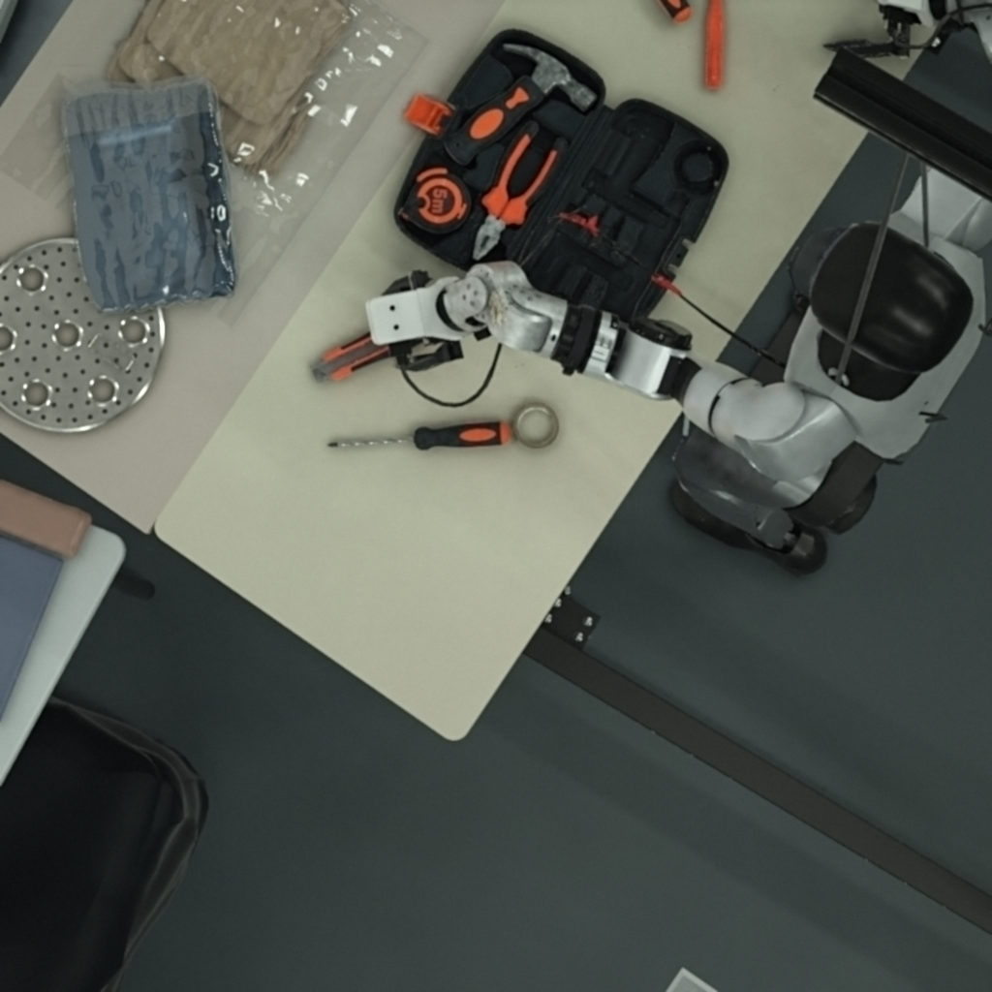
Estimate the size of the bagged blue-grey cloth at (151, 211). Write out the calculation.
True size ≈ 23.2 cm
Opposite edges: (138, 83), (162, 306)
Apparent size = √((162 − 138)² + (306 − 83)²) = 224 px
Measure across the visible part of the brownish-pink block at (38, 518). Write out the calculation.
True size ≈ 5.0 cm
Opposite edges: (29, 541), (47, 498)
Apparent size = √((47 − 29)² + (541 − 498)²) = 47 px
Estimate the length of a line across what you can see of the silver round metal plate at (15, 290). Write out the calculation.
True size ≈ 15.8 cm
Opposite edges: (13, 335), (165, 335)
Apparent size = 165 − 13 = 152 px
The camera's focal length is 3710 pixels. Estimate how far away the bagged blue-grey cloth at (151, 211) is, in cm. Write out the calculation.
Distance = focal length × true size ÷ apparent size = 3710 × 23.2 ÷ 224 = 384.2 cm
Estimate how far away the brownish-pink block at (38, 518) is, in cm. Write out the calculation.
Distance = focal length × true size ÷ apparent size = 3710 × 5.0 ÷ 47 = 394.7 cm
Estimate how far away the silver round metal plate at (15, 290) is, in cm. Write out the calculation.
Distance = focal length × true size ÷ apparent size = 3710 × 15.8 ÷ 152 = 385.6 cm
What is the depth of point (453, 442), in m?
3.798
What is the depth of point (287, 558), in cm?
382.0
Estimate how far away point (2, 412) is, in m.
3.843
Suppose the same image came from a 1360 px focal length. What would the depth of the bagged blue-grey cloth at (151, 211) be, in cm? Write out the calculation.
Distance = focal length × true size ÷ apparent size = 1360 × 23.2 ÷ 224 = 140.9 cm
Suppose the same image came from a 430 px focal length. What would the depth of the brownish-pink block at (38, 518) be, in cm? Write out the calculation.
Distance = focal length × true size ÷ apparent size = 430 × 5.0 ÷ 47 = 45.7 cm
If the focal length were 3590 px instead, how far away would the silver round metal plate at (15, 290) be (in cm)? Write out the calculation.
Distance = focal length × true size ÷ apparent size = 3590 × 15.8 ÷ 152 = 373.2 cm
